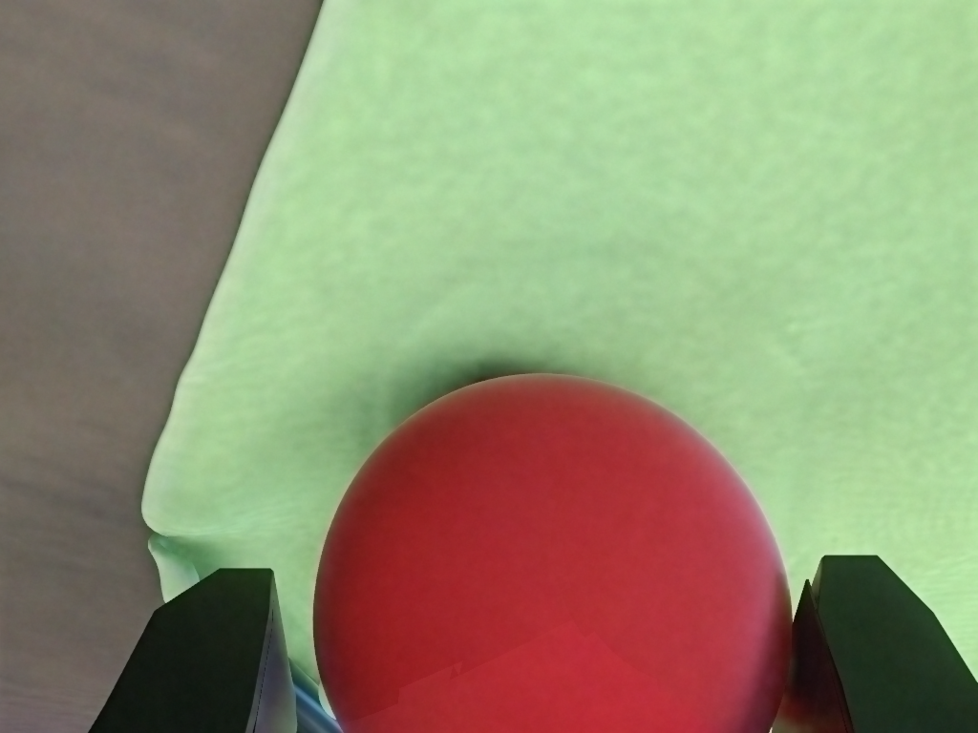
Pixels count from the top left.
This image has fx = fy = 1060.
> Would the tool's pointing direction hit within 3 centimetres of the surface at column 212, row 88? (Y/N)
N.
> From the camera, how far is the surface at column 212, row 88? A rough figure will do. Say it as you would aloud.
Eleven centimetres.
> Looking at the gripper, is the surface at column 216, row 314 off to its left or its right?
Left.
> How much lateral travel brings the tool tip in line with the surface at column 38, row 480? A rough figure will do. Say it as you would aloud.
Left seven centimetres.
> If the end effector travels 1.4 centimetres straight along where it's pointed, does it stop short of the surface at column 216, row 314? (Y/N)
Y.
